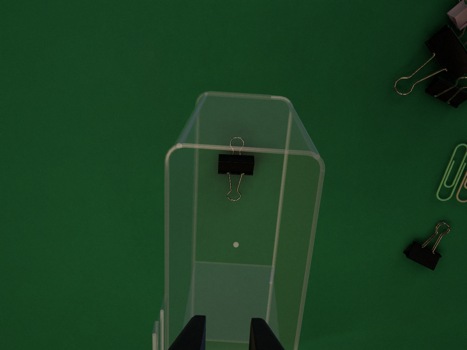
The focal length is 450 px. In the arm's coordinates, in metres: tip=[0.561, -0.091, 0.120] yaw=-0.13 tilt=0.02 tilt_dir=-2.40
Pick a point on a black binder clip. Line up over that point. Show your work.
Black binder clip: pixel (427, 260)
Where the gripper would land: (234, 179)
Gap right in the image: about 0.092 m
Gap up in the image: about -0.034 m
Image right, in the arm's axes = (cos(yaw), sin(yaw)) = (cos(-0.13), sin(-0.13)) = (0.992, -0.130)
Image up, in the arm's axes = (-sin(yaw), cos(yaw)) = (0.130, 0.992)
Move = gap right * image right + gap up * image up = 0.092 * (0.992, -0.130) + (-0.034) * (0.130, 0.992) = (0.087, -0.046) m
New position = tip + move = (0.561, -0.091) + (0.087, -0.046) = (0.648, -0.137) m
Length of the move = sqrt(0.087^2 + (-0.046)^2) = 0.098 m
Already lined up (within 0.02 m)? 0.098 >= 0.02, so no
